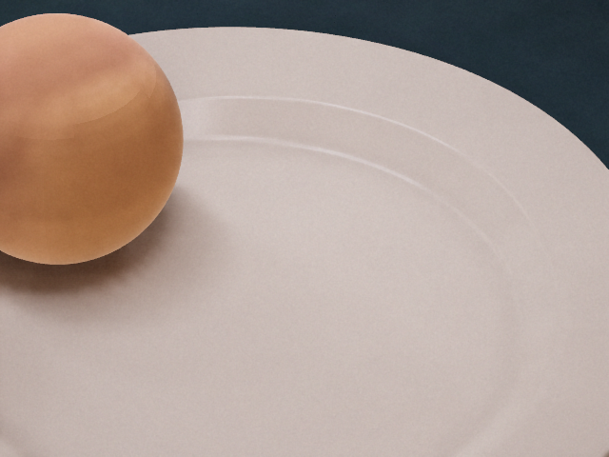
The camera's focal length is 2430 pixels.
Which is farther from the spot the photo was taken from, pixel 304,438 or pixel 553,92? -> Pixel 553,92.
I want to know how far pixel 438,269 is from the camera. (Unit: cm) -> 61.1 centimetres.
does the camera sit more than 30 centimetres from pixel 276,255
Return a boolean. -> True
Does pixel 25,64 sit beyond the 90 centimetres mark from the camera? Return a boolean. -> False
